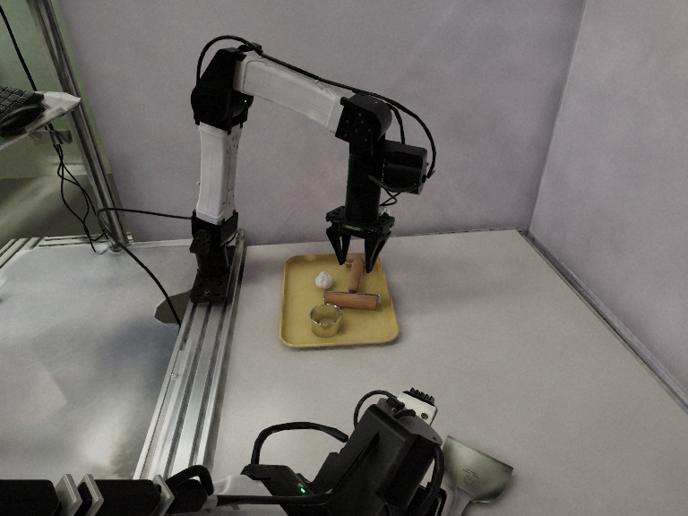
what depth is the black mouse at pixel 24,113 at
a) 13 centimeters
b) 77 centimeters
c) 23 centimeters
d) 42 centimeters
b) 77 centimeters
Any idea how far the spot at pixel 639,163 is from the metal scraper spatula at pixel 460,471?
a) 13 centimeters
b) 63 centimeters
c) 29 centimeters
b) 63 centimeters
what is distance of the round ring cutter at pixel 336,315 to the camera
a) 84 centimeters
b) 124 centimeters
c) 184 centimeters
a) 84 centimeters
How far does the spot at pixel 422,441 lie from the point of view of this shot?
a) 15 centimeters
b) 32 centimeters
b) 32 centimeters
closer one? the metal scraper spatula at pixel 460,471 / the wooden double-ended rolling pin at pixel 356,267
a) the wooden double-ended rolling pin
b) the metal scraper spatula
b) the metal scraper spatula
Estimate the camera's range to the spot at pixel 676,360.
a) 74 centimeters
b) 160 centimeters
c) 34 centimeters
a) 74 centimeters
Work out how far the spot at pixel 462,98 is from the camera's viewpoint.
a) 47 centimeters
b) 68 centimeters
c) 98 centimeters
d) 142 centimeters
c) 98 centimeters
